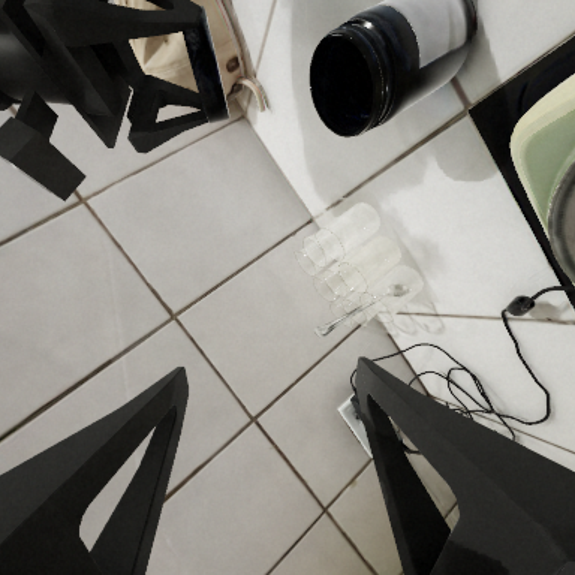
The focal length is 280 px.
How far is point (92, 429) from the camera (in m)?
0.07
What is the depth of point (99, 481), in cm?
6.1
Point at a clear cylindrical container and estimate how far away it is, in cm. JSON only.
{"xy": [390, 294], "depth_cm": 34.2}
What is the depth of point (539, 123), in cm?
13.9
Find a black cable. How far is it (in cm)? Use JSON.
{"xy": [520, 309], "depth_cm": 23.9}
